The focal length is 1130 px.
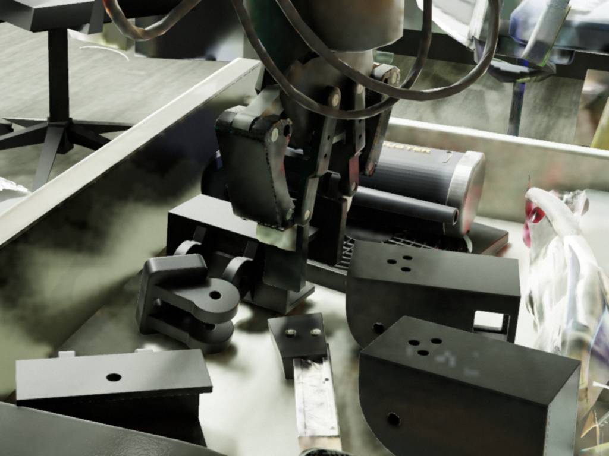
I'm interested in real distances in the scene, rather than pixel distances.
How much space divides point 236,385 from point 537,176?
0.908 ft

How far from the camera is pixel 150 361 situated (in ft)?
1.52

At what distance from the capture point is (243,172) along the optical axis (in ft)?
1.67

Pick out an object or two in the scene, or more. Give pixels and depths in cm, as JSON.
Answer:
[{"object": "metal bar", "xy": [305, 358], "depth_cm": 51.9}]

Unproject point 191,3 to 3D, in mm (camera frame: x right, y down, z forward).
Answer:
(-44, -87, 438)

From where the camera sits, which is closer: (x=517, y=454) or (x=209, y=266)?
(x=517, y=454)

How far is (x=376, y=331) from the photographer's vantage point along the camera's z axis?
540 mm

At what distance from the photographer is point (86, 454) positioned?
406 mm

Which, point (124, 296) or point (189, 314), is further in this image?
point (124, 296)

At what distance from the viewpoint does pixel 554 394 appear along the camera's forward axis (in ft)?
1.43

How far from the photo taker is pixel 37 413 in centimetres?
42.8

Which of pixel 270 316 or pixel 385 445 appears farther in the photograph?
pixel 270 316

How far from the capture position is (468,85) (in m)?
0.53

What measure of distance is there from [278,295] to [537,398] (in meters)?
0.18

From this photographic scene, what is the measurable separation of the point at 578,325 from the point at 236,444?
159 mm

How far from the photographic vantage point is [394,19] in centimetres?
51.9

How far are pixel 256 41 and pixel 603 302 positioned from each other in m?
0.20

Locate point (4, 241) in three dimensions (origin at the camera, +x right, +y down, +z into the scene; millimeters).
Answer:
(-125, 6, 474)
